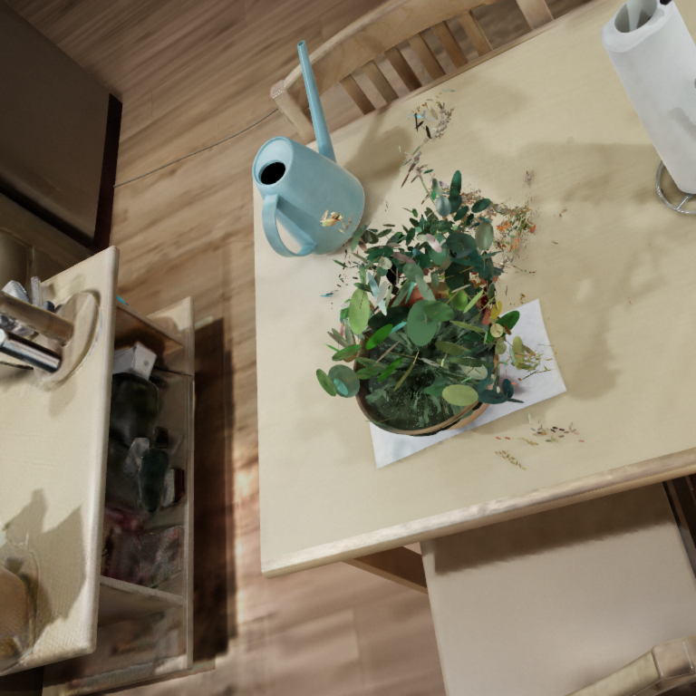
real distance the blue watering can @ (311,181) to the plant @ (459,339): 0.37 metres.
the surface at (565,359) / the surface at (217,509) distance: 1.41 metres.
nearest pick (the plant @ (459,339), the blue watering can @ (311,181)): The plant.
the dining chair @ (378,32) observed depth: 1.42 metres.
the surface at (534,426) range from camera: 1.08 metres.
